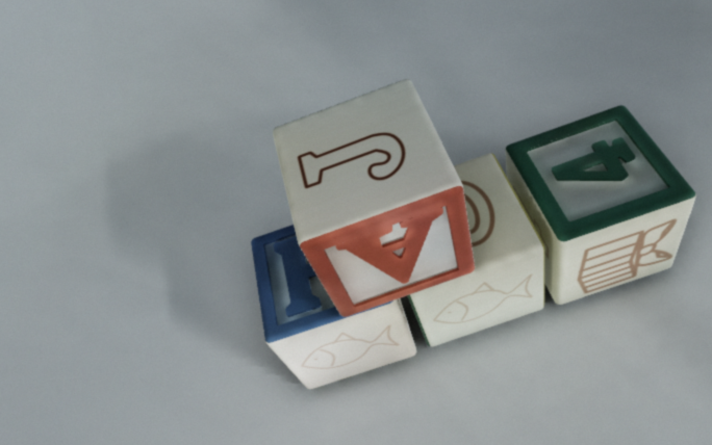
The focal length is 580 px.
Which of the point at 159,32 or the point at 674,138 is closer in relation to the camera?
the point at 674,138

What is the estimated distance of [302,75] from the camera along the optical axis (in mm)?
222

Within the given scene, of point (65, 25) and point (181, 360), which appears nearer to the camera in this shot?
point (181, 360)

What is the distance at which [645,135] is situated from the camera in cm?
13.2

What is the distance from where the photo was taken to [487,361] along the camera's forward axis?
143 mm

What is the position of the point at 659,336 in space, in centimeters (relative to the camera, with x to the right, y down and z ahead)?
(7.0, 2.6, 13.6)

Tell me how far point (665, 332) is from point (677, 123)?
0.066m

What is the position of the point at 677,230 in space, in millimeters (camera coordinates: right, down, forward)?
(71, 2, 130)

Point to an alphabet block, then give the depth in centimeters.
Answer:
[342, 190], 10.4 centimeters

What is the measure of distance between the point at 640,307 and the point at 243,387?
0.335 feet

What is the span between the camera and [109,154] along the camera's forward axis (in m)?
0.223

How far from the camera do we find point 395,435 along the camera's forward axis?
13.8 centimetres

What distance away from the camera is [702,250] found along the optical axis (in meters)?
0.146

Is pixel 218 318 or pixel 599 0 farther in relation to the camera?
pixel 599 0

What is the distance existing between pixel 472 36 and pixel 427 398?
132 millimetres

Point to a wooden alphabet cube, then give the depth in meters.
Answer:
(624, 219), 0.122 meters

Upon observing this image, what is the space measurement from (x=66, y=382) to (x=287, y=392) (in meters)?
0.069

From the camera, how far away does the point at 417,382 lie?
0.144m

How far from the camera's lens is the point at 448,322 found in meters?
0.138
